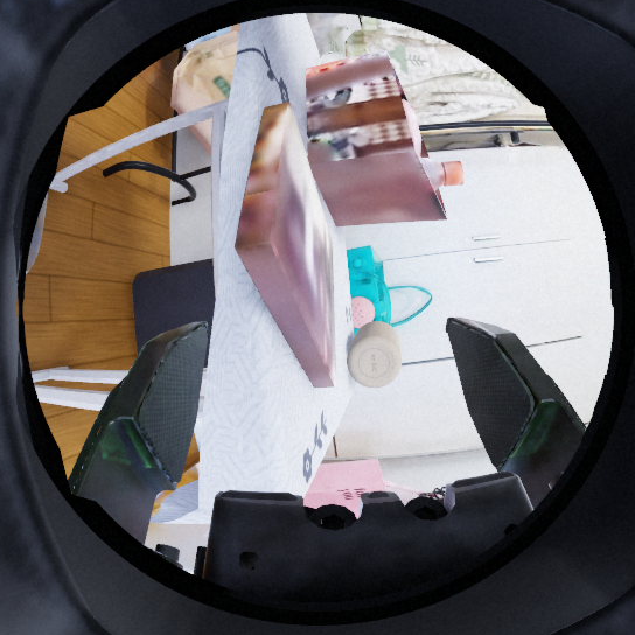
The flat box at column 285, row 276 — depth?
[A] 0.153 m [B] 0.263 m [C] 0.089 m
[A]
From where this photo was taken, how far away is the beige cup at column 370, row 360?
[A] 0.220 m [B] 0.439 m [C] 0.878 m [D] 0.110 m
[B]
Quick check: how far is the flat box at column 285, row 276 from the beige cup at column 370, row 360?
[A] 0.171 m [B] 0.308 m [C] 0.053 m [D] 0.095 m
[B]
Estimate the camera's range to the point at column 239, row 586. [metres]
0.023 m.
whats closer to the camera the point at column 305, row 454 or the point at column 581, row 466
[A] the point at column 581, row 466 [B] the point at column 305, row 454
[A]
